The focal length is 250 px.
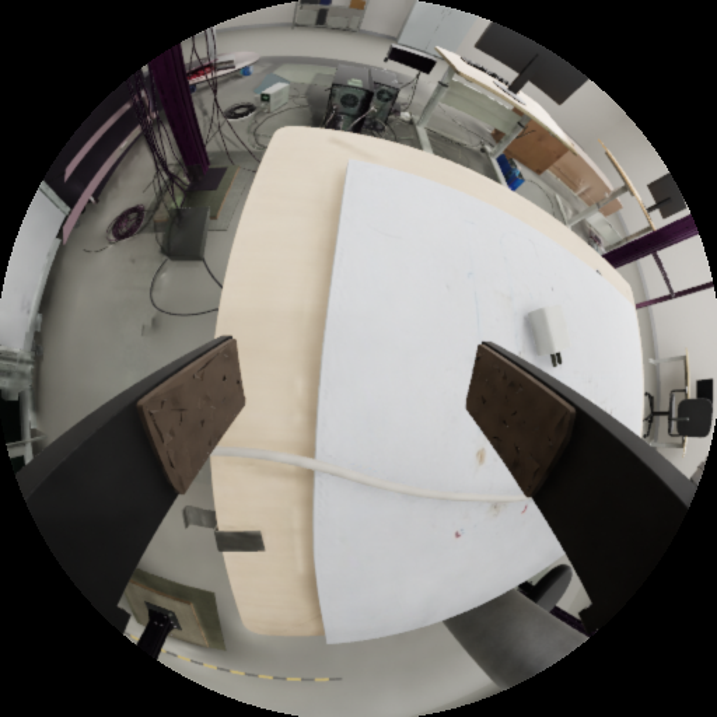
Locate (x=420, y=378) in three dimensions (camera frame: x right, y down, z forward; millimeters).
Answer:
(48, 15, 187)

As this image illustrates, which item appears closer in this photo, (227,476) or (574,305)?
(227,476)

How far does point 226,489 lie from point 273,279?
173mm

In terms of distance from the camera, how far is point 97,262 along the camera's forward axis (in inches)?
24.57

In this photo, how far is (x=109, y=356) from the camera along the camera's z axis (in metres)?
0.63

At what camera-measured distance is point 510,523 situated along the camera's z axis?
0.641 feet

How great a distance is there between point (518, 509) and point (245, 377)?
0.990 feet

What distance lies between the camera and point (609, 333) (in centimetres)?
29.2

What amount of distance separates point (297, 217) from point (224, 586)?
1246 millimetres

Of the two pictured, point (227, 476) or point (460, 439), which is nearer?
point (227, 476)

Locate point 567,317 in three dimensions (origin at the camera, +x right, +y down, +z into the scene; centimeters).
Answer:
(28.1, -5.5, 25.0)

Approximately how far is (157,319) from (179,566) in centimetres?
100.4

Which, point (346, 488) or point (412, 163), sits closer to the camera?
point (346, 488)

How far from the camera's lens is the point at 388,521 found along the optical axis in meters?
0.17

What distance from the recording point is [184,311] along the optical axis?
72.7 centimetres

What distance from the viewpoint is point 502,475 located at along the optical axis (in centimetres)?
19.7

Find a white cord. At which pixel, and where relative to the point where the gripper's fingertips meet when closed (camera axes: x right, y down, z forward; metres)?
(241, 453), offset (-0.081, 0.060, 0.072)

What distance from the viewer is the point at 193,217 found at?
715 mm
